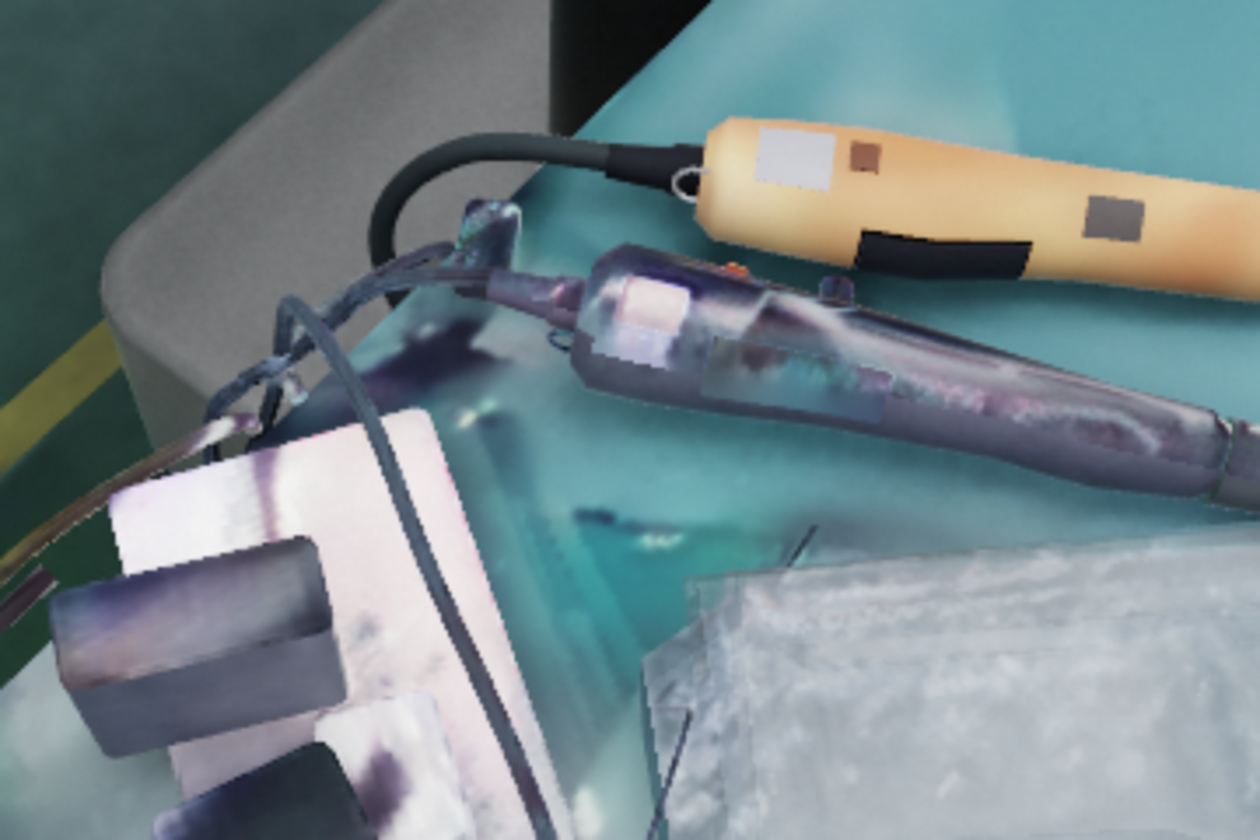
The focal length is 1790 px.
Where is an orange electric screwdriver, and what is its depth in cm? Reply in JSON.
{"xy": [820, 204], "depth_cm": 54.4}
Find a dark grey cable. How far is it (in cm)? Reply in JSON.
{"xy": [484, 152], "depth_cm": 57.6}
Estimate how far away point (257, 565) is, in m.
0.44
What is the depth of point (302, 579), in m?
0.44
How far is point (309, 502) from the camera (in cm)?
50.8
